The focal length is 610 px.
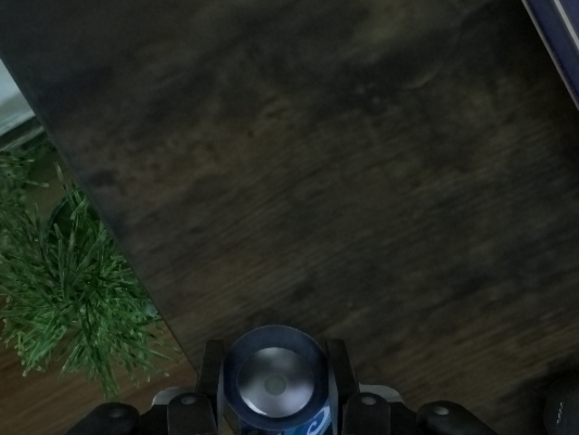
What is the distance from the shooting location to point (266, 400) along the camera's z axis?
20.4 centimetres

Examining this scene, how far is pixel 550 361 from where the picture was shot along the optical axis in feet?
0.864

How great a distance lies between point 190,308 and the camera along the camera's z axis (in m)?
0.253

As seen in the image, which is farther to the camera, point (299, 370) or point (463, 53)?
point (463, 53)

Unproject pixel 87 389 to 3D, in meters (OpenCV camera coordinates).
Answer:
(-0.364, 0.310, 1.085)

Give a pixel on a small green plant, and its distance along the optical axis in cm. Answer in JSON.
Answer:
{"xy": [88, 258], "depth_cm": 58.9}

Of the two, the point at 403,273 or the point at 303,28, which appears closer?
the point at 303,28

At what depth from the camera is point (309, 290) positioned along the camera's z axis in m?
0.252

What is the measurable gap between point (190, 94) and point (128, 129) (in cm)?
2.8

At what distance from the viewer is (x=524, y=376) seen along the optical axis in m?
0.265

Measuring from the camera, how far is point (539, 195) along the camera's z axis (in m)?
0.246

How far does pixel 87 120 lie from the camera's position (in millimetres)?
233

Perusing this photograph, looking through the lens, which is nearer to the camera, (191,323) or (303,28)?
(303,28)

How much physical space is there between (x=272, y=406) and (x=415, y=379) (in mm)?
84

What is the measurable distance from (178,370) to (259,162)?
911mm

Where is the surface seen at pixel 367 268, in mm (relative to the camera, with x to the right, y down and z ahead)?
(31, 21, 251)

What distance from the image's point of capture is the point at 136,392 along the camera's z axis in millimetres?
1088

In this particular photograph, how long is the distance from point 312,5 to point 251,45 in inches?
1.06
